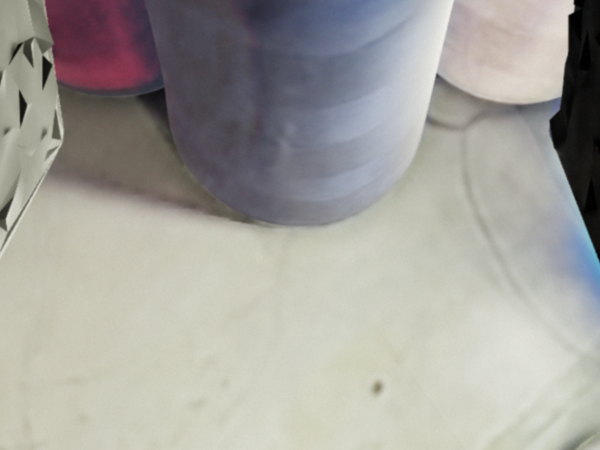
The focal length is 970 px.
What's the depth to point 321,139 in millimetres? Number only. 131
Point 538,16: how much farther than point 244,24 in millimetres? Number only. 51
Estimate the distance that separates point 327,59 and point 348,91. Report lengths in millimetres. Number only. 12
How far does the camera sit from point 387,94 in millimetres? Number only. 123
